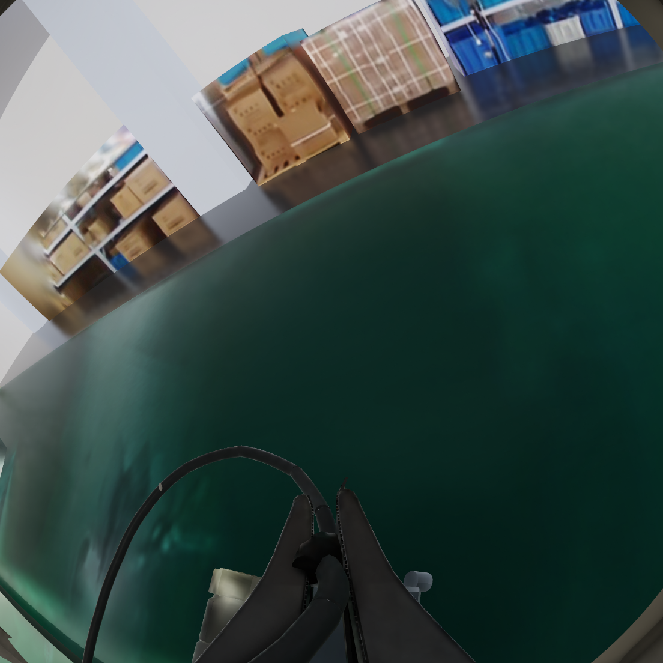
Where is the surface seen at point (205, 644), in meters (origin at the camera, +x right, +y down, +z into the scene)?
(-0.053, 0.139, 0.123)

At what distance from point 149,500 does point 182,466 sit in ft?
0.093

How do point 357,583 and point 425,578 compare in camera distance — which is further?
point 425,578

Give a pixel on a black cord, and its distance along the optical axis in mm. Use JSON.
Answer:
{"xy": [323, 575], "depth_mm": 58}

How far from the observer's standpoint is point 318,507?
114 millimetres

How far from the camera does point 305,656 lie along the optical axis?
3.8 centimetres

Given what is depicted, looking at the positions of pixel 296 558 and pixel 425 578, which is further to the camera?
pixel 425 578

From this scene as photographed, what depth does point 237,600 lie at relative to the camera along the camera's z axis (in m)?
0.139

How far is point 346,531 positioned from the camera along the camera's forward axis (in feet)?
0.247

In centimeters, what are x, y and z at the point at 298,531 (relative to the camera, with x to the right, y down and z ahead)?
(-0.7, 4.5, 7.8)

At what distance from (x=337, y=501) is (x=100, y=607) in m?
0.166

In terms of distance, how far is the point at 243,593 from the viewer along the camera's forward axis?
140 mm

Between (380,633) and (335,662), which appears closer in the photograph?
(380,633)

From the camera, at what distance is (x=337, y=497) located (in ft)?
0.297

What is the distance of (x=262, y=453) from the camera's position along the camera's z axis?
16.0 centimetres

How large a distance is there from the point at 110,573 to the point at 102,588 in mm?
11

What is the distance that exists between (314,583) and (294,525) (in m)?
0.018

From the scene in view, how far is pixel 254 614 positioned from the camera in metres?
0.051
